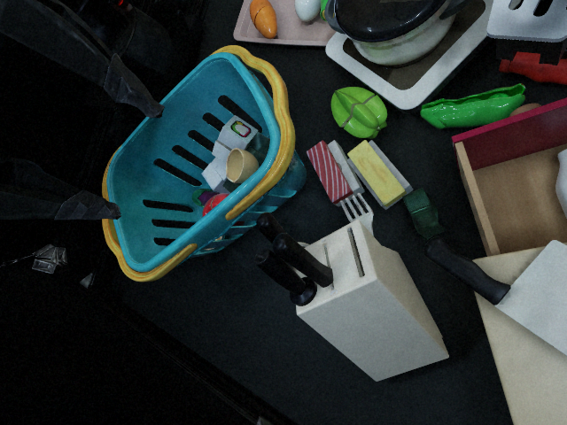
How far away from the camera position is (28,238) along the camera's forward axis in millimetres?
659

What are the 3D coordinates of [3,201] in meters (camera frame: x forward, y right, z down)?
(0.177, -0.149, -0.006)

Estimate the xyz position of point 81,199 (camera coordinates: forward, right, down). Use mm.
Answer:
(196, -119, -8)

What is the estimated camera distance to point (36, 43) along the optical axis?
152 mm

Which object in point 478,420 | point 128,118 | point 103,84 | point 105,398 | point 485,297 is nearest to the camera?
point 103,84

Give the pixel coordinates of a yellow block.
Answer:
(385, 193)

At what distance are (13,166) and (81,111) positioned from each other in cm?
62.2

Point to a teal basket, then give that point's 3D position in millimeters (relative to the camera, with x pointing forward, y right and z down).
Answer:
(128, 191), at (446, -208, -28)

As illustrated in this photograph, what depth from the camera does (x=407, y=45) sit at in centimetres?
32.5

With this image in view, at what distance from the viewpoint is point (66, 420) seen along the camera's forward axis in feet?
1.013

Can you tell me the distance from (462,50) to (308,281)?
278 mm

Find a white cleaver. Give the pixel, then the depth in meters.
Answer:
[539,298], 0.199 meters

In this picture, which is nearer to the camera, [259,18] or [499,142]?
[499,142]

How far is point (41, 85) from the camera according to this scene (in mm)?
652

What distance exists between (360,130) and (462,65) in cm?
11.9

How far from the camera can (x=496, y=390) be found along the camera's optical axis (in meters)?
0.294

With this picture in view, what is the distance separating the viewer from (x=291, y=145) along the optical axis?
0.304 meters

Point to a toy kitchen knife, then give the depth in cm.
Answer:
(292, 250), 23.1 cm

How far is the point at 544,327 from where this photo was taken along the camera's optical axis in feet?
0.642

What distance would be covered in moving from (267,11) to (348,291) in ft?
1.427

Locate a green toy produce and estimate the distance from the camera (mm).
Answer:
(341, 96), 386 mm

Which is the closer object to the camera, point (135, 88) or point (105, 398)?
point (135, 88)
